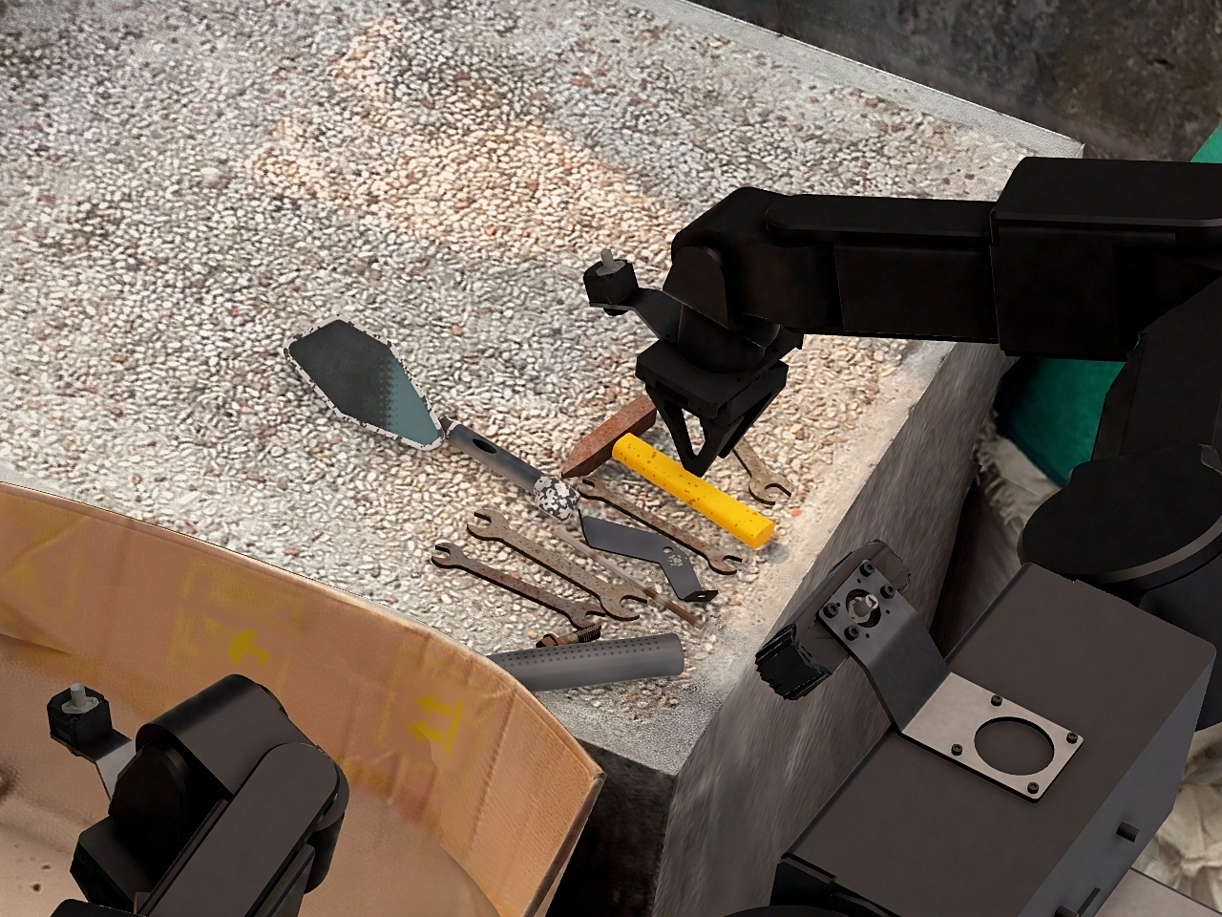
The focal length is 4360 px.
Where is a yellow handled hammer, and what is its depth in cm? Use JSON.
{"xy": [620, 426], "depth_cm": 290.7}
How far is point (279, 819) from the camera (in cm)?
218.7
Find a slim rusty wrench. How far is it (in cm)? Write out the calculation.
Position in the image: (662, 527)
Edges: (589, 490), (723, 560)
Size in the image = √((723 - 589)² + (560 - 490)²) = 151 px
Physical size ≈ 10.4 cm
Depth = focal length × physical size / size in the image = 4360 × 10.4 / 151 = 300.3 cm
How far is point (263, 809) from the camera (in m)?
2.189
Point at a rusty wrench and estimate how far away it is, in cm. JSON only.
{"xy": [503, 533], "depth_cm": 283.6}
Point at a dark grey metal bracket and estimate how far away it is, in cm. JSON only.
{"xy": [652, 547], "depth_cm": 284.0}
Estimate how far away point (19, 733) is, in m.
2.880
